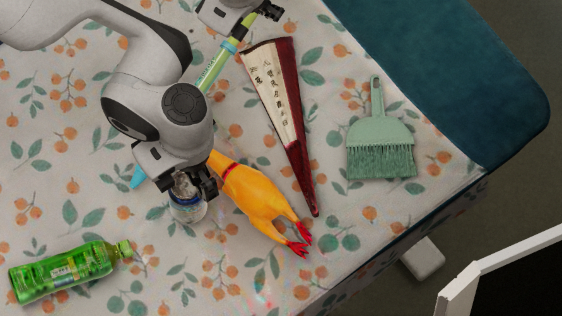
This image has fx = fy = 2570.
To grasp the green plastic bottle seen at [38, 275], the gripper must open about 0.06 m.
